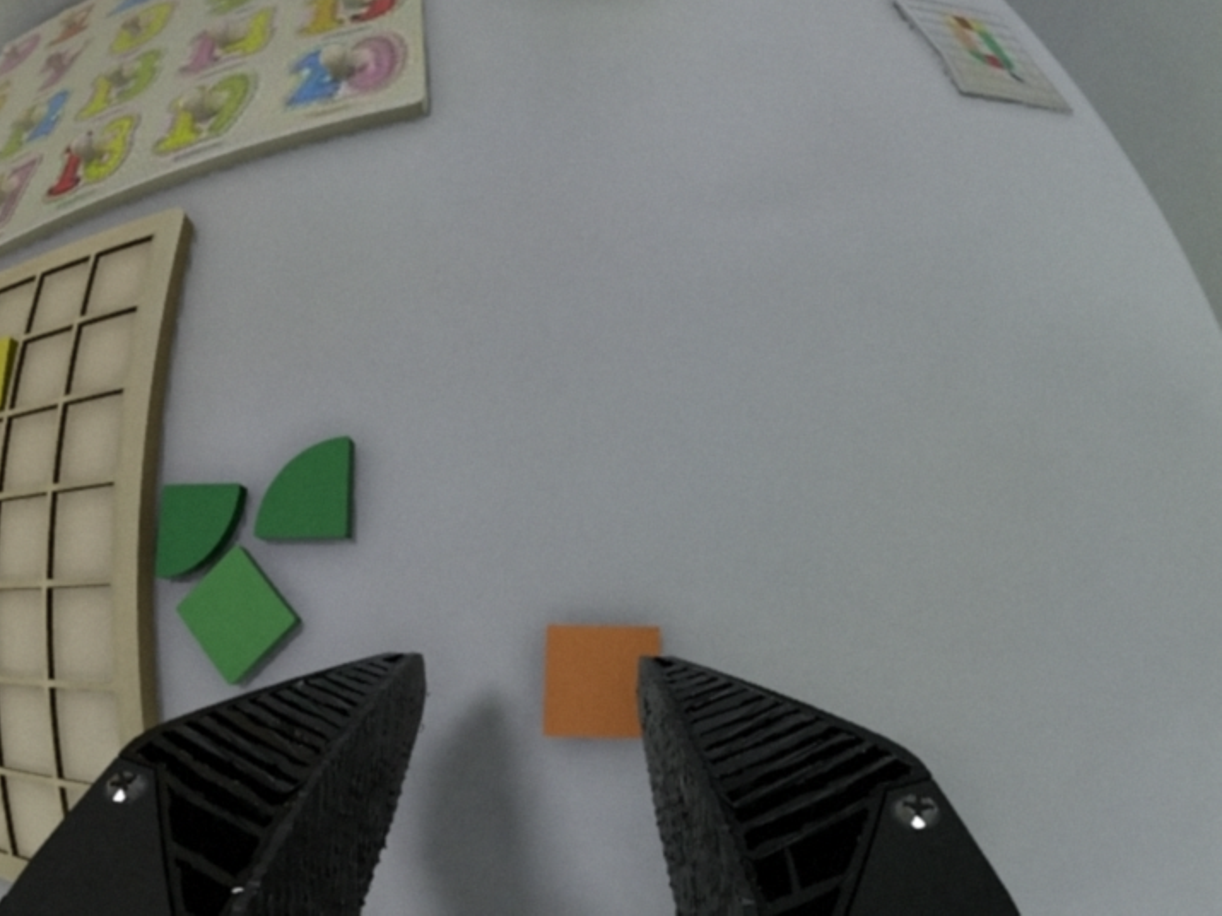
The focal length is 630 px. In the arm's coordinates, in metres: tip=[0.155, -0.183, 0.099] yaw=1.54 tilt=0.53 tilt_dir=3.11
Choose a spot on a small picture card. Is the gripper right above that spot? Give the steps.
Small picture card: pixel (973, 33)
Spot straight below the gripper: (540, 665)
Gap right in the image ≈ 0.223 m
Gap up in the image ≈ 0.279 m
Image right, in the arm's axes = (cos(yaw), sin(yaw)) = (cos(1.54), sin(1.54)) = (0.031, 1.000)
Image up, in the arm's axes = (-sin(yaw), cos(yaw)) = (-1.000, 0.031)
Move = gap right × image right + gap up × image up = 0.223 × (0.031, 1.000) + 0.279 × (-1.000, 0.031) = (-0.272, 0.232) m
Target = tip + move = (0.155, -0.183) + (-0.272, 0.232) = (-0.117, 0.049) m
Length of the move = √((-0.272)² + 0.232²) = 0.358 m
Lined up (within 0.02 m)? 0.358 ≥ 0.02, so no
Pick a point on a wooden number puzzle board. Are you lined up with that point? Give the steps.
Wooden number puzzle board: pixel (277, 23)
Spot straight below the gripper: (540, 665)
Gap right in the image ≈ -0.113 m
Gap up in the image ≈ 0.235 m
Image right, in the arm's axes = (cos(yaw), sin(yaw)) = (cos(1.54), sin(1.54)) = (0.031, 1.000)
Image up, in the arm's axes = (-sin(yaw), cos(yaw)) = (-1.000, 0.031)
Move = gap right × image right + gap up × image up = -0.113 × (0.031, 1.000) + 0.235 × (-1.000, 0.031) = (-0.239, -0.106) m
Target = tip + move = (0.155, -0.183) + (-0.239, -0.106) = (-0.084, -0.289) m
Length of the move = √((-0.239)² + (-0.106)²) = 0.261 m
Lined up (within 0.02 m)? 0.261 ≥ 0.02, so no
